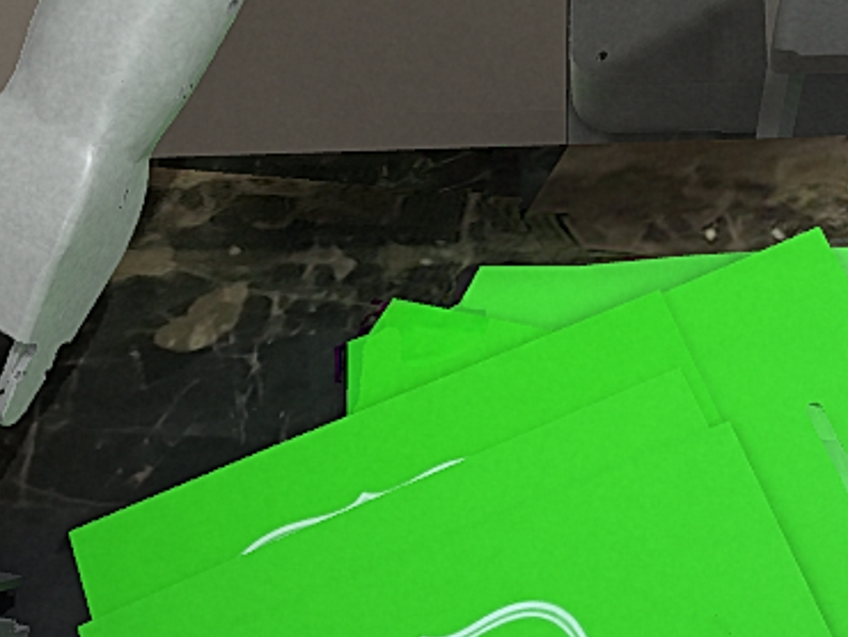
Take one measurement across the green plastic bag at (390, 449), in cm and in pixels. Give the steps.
Physical size ≈ 40.0 cm
Edges: (73, 548), (691, 356)
Size in pixels = sqrt((691 - 73)^2 + (548 - 356)^2) = 647 px
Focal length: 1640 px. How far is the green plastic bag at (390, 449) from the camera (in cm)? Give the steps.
Distance = focal length * physical size / size in pixels = 1640 * 40.0 / 647 = 101.4 cm
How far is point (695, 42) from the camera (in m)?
1.559
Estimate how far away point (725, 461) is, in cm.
97.6
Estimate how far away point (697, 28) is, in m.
1.548
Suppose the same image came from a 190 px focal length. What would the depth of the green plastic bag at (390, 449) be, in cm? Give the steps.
Distance = focal length * physical size / size in pixels = 190 * 40.0 / 647 = 11.7 cm
